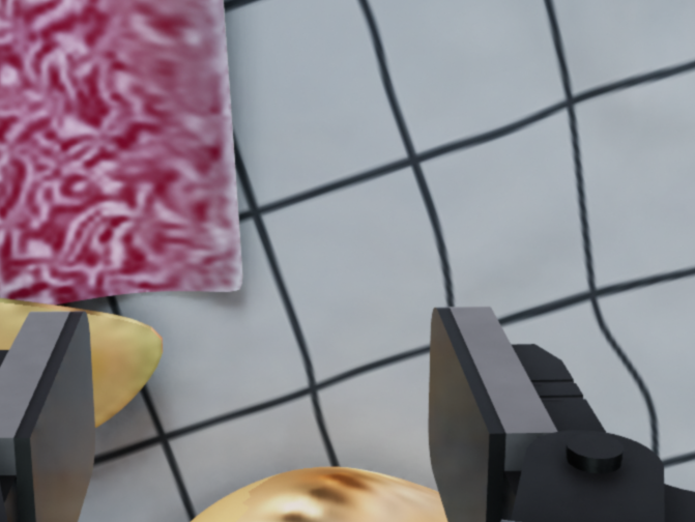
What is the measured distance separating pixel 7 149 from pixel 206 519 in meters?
0.091

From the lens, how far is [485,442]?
0.406ft

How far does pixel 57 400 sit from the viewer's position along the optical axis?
0.133 meters

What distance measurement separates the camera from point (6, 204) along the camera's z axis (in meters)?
0.270

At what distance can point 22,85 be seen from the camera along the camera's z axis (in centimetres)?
26.4

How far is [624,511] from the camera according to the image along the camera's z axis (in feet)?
0.349

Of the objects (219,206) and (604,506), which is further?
(219,206)

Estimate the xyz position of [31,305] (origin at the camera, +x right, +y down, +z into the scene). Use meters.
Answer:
(-0.071, 0.010, 0.275)

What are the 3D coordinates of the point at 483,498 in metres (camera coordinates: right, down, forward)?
(0.013, 0.023, 0.126)

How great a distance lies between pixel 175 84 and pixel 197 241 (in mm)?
37

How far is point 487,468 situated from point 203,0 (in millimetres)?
165

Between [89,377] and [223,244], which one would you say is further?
[223,244]

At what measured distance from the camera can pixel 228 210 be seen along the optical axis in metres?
0.279

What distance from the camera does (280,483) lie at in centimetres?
27.4

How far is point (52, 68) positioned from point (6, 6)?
0.66 inches

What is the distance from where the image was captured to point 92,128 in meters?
0.274

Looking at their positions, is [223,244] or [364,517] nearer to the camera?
[364,517]
